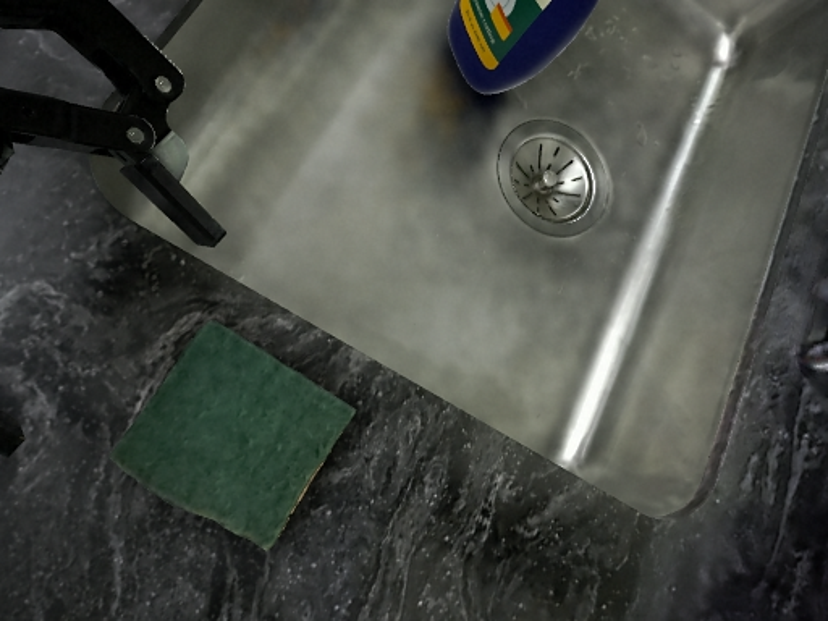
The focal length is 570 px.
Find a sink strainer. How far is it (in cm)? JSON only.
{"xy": [561, 198], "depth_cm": 54.8}
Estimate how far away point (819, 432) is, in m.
0.375
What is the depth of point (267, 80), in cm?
44.9
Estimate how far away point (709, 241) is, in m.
0.482
